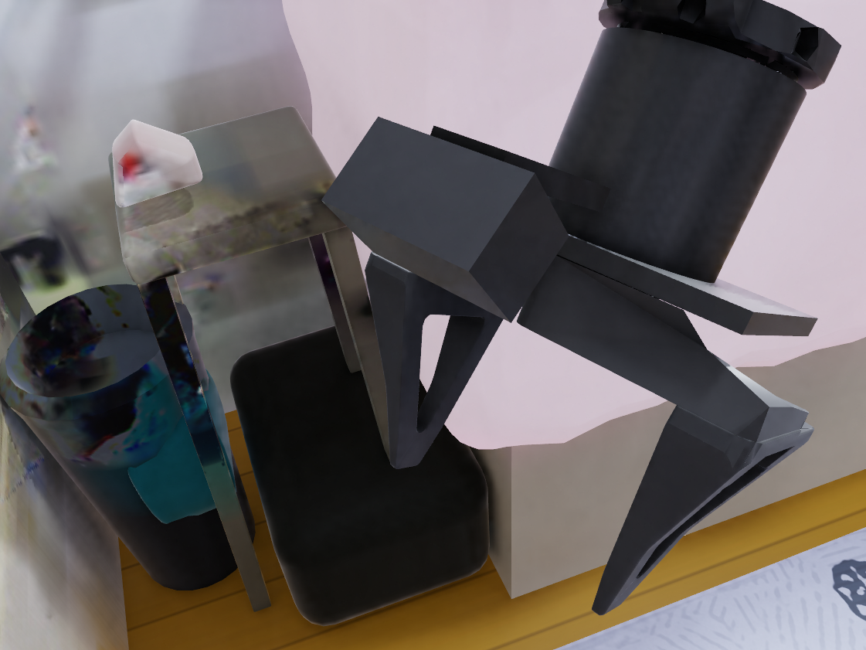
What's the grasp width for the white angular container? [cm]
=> 8 cm wide.
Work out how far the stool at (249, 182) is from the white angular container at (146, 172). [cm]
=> roughly 12 cm
